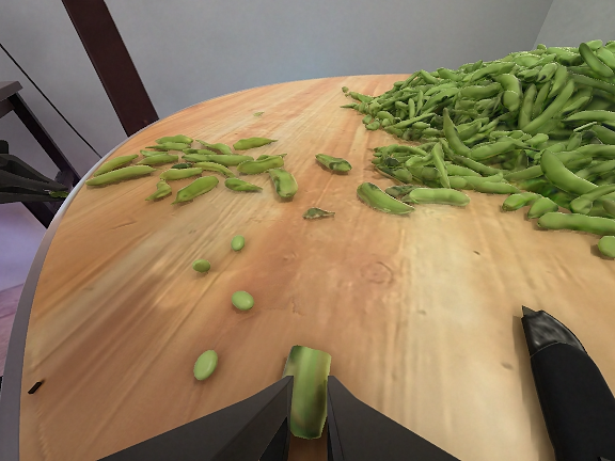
Is the surface at column 566, row 157 more remote from the camera than the black utility knife @ column 560, row 364? Yes or no?
Yes
How far is the green pod @ column 306, row 423 from me, looking through this camera? Tell me briefly.
0.085m, roughly.
Estimate how far from the lens the surface at column 592, row 430 is. Tell me briefly.
Close to 0.070m.
closer to camera: the surface at column 561, row 183 or the surface at column 211, row 169? Answer in a sentence.
That's the surface at column 561, row 183.
